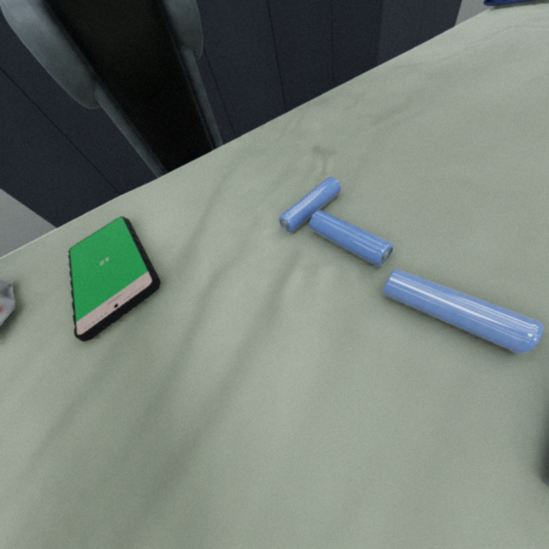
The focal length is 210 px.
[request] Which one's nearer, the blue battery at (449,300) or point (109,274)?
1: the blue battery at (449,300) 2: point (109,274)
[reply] 1: the blue battery at (449,300)
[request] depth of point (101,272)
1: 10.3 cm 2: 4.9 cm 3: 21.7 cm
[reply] 3: 21.7 cm
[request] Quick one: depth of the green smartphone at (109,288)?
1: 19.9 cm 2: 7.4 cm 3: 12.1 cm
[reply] 1: 19.9 cm
